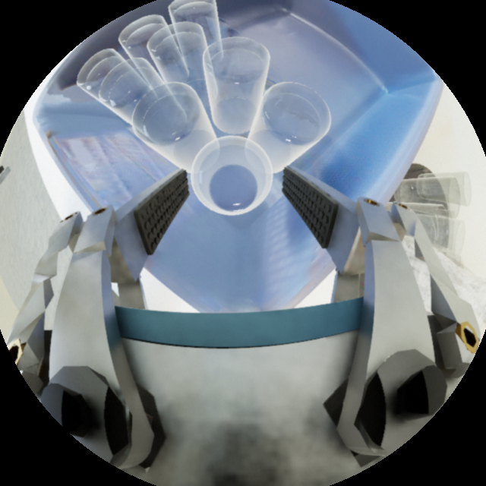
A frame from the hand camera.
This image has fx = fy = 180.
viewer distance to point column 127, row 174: 13 cm
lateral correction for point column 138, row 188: left
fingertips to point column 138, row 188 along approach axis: 1 cm
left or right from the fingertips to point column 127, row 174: left
